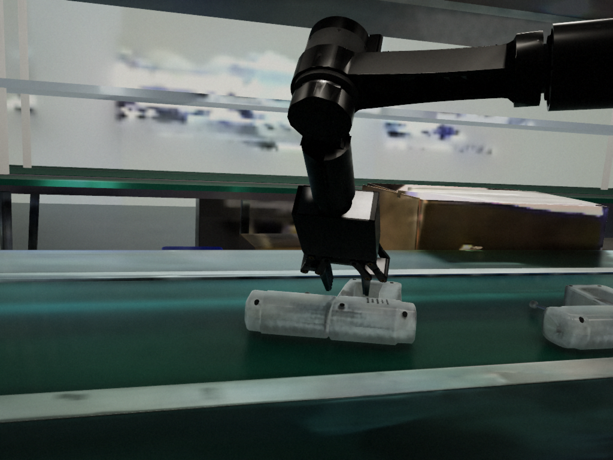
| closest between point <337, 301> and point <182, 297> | Point <337, 301>. |
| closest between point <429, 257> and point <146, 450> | Point <146, 450>. |
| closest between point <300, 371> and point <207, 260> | Point <300, 371>. |
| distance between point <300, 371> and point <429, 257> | 0.716 m. |
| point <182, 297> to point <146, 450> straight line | 0.418 m. |
